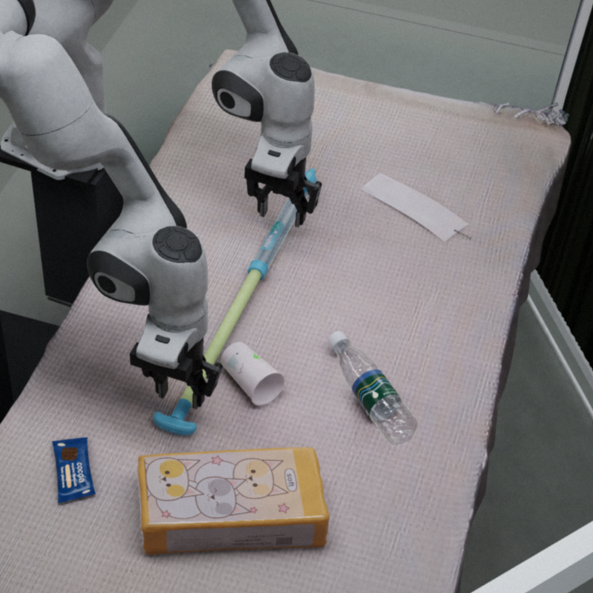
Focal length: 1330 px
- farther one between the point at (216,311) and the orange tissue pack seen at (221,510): The point at (216,311).
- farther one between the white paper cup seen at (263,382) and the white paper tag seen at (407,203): The white paper tag.
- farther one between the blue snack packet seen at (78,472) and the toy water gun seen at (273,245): The toy water gun.
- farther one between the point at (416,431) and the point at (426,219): The point at (426,219).
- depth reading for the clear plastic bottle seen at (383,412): 2.11 metres.
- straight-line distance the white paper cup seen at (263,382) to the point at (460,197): 0.61 metres.
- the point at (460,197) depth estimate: 2.56 metres.
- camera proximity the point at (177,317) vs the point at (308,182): The point at (177,317).
